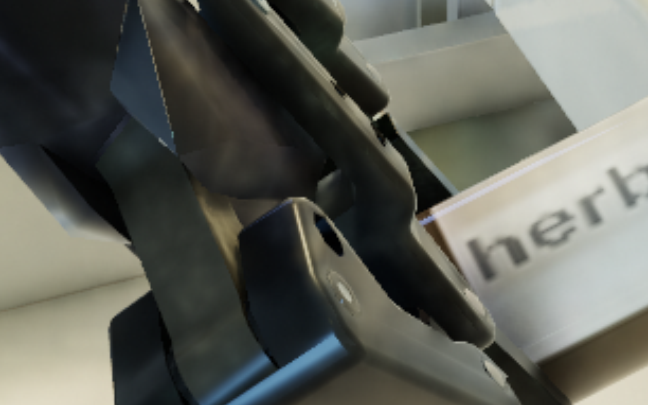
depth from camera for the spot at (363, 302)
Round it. 0.16 m
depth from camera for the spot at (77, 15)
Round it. 0.16 m
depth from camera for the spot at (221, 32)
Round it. 0.19 m
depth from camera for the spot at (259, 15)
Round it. 0.19 m
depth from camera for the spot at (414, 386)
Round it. 0.17 m
